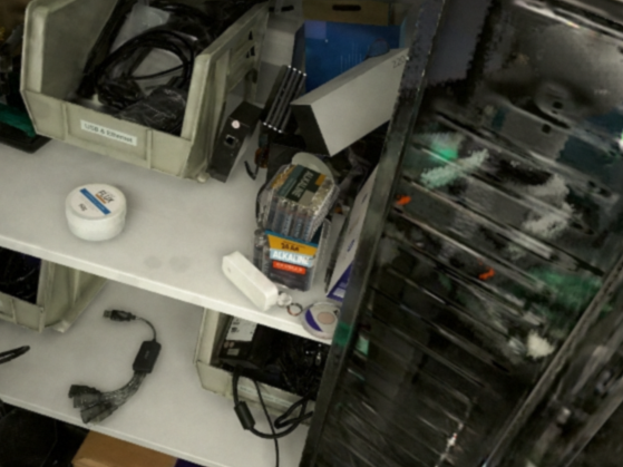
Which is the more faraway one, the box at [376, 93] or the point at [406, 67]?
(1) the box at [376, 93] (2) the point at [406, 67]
1

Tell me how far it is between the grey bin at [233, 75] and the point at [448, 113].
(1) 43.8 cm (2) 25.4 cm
1

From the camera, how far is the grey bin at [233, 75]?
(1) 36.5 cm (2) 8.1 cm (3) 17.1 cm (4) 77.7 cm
4

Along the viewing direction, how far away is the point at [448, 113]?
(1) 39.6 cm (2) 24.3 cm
1

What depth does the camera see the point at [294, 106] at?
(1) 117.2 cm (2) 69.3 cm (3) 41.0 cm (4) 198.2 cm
2

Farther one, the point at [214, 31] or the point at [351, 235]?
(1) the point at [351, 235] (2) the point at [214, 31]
2

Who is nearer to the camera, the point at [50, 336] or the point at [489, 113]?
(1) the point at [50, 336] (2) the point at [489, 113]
2

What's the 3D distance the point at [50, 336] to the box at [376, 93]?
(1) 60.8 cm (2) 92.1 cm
1

